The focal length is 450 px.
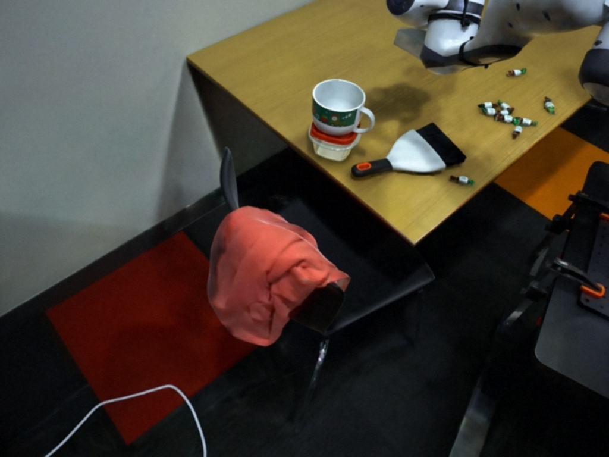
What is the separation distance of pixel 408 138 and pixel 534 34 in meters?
0.511

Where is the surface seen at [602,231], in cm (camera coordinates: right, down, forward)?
(62.5, 0.7, 95.5)

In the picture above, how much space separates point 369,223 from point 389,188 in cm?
27.3

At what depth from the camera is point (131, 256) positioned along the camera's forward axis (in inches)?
70.51

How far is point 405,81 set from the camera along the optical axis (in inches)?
53.08

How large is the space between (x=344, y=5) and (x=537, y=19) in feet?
3.654

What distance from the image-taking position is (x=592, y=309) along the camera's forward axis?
84.3cm

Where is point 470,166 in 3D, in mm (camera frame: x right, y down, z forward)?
(419, -156, 1150)

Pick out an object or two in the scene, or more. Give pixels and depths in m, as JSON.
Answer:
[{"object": "clear plastic container", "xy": [328, 154], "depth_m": 1.109}, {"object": "white mug", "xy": [344, 118], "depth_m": 1.010}, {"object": "coral cloth", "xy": [293, 269], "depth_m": 0.854}]

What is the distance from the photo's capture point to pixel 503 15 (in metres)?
0.673

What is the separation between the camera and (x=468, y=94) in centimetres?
132.4

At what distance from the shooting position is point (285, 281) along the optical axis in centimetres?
87.5

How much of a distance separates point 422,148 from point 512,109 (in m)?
0.344

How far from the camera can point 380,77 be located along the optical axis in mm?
1357

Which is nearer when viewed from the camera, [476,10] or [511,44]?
[511,44]

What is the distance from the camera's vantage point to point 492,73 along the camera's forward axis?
1.392 m

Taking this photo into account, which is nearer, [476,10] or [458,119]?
[476,10]

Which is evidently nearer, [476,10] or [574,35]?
[476,10]
